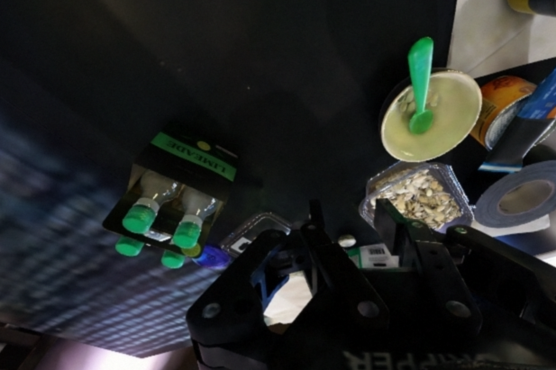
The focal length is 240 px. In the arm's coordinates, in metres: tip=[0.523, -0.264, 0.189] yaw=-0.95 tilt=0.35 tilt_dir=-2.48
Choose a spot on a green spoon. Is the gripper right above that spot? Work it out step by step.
Green spoon: at (420, 57)
Going straight down, the gripper lands at: (319, 97)
Offset right in the picture ≈ 0.082 m
Offset up in the picture ≈ 0.066 m
Picture right, in the arm's axes = (cos(yaw), sin(yaw)) = (cos(-0.95), sin(-0.95)) = (0.582, -0.813)
Picture up, in the arm's axes = (-sin(yaw), cos(yaw)) = (0.813, 0.582)
Move = offset right · picture right + offset up · picture up = 0.082 · (0.582, -0.813) + 0.066 · (0.813, 0.582) = (0.101, -0.028) m
Target = tip + move = (0.523, -0.264) + (0.101, -0.028) = (0.624, -0.292) m
Distance to move = √(0.101² + (-0.028)²) = 0.105 m
Lined up (within 0.02 m)? 0.105 ≥ 0.02, so no
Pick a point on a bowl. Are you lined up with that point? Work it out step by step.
Bowl: at (455, 116)
Going straight down, the gripper lands at: (319, 97)
Offset right in the picture ≈ 0.174 m
Offset up in the picture ≈ -0.018 m
Picture right, in the arm's axes = (cos(yaw), sin(yaw)) = (cos(-0.95), sin(-0.95)) = (0.582, -0.813)
Picture up, in the arm's axes = (-sin(yaw), cos(yaw)) = (0.813, 0.582)
Move = offset right · picture right + offset up · picture up = 0.174 · (0.582, -0.813) + (-0.018) · (0.813, 0.582) = (0.087, -0.152) m
Target = tip + move = (0.523, -0.264) + (0.087, -0.152) = (0.610, -0.416) m
Distance to move = √(0.087² + (-0.152)²) = 0.175 m
Lined up (within 0.02 m)? 0.175 ≥ 0.02, so no
